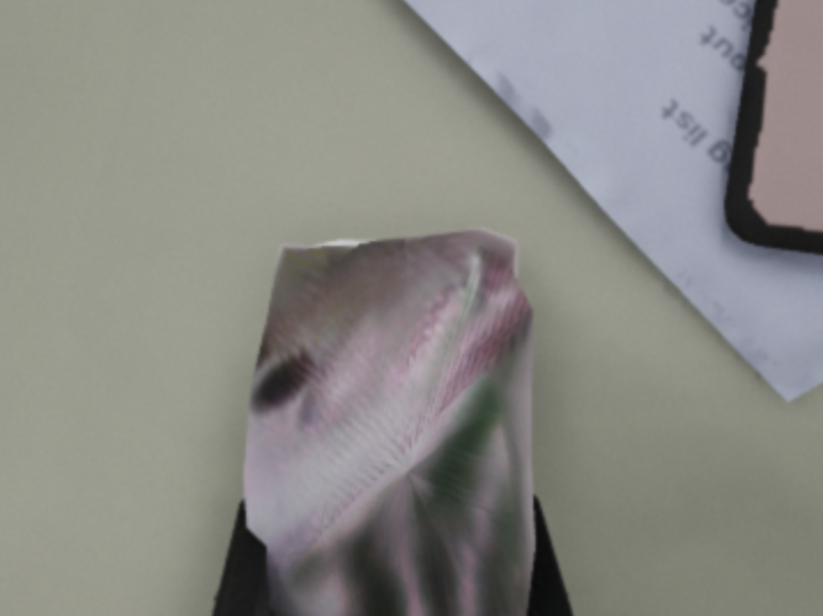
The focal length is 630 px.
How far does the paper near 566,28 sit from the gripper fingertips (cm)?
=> 13.6 cm
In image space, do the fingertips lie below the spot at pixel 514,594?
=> no
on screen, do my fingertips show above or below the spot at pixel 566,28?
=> below
